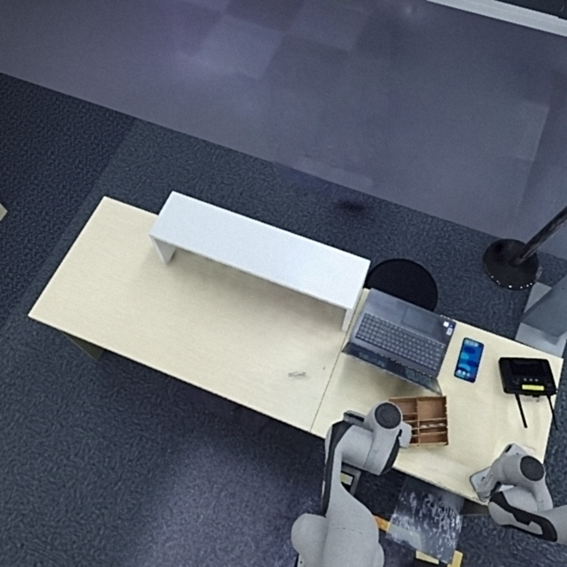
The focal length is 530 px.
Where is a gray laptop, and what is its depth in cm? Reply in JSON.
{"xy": [399, 338], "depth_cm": 203.5}
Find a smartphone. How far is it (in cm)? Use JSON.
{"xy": [466, 362], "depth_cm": 199.5}
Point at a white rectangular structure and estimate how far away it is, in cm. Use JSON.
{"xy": [207, 231], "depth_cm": 196.1}
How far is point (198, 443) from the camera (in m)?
2.602
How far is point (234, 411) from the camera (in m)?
2.664
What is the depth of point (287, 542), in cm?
241.7
